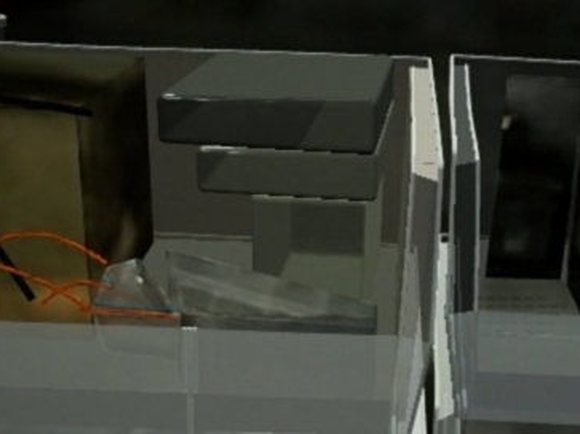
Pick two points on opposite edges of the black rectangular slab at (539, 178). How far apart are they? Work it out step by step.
Physical size ≈ 4.1 cm
Edges: (497, 174), (571, 182)
Apparent size = √((571 - 497)² + (182 - 174)²) = 74 px
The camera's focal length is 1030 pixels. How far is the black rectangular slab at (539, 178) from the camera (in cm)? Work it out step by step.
Distance from the camera = focal length · physical size / apparent size = 1030 · 4.1 / 74 = 57.1 cm
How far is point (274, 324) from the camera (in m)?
0.441
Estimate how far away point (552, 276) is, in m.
0.569
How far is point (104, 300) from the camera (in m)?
0.425
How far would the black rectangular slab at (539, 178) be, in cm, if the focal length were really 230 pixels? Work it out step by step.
Distance from the camera = focal length · physical size / apparent size = 230 · 4.1 / 74 = 12.7 cm
